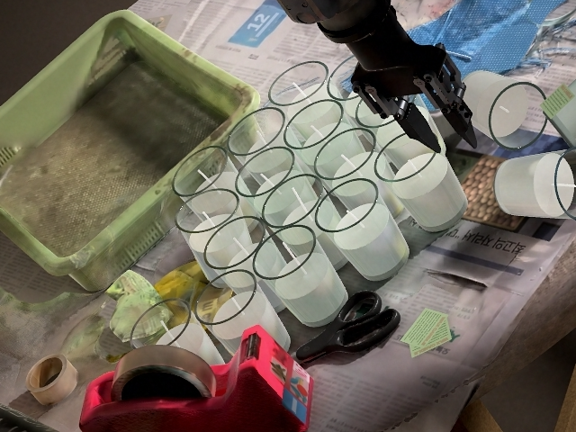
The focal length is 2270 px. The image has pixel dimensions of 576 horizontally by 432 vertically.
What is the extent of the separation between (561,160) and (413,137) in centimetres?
16.2

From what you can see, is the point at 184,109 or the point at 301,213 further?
the point at 184,109

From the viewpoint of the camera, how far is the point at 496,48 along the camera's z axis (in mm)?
2394

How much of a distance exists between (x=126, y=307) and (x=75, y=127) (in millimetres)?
417

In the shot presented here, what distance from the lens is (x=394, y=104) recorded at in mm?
2059

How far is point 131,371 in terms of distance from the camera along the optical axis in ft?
6.975

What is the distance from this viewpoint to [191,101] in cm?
261.3

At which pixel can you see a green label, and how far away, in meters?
(420, 326), 2.148 meters

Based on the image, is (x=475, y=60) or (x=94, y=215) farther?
(x=94, y=215)

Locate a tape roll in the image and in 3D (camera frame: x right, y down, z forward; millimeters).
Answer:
(175, 373), at (-105, 147, 2123)

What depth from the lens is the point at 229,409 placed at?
6.975ft

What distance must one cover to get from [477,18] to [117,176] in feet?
1.486

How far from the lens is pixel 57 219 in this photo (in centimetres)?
258.4

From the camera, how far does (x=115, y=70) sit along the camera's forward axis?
107.64 inches

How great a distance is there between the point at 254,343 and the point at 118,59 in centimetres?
71.6

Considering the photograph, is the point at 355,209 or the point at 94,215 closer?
the point at 355,209

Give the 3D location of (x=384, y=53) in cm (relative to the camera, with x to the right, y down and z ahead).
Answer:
(8.4, -14.2, 198.6)

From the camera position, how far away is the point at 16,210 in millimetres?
2639

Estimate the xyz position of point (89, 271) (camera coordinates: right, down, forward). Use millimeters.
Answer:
(-212, 59, 2425)
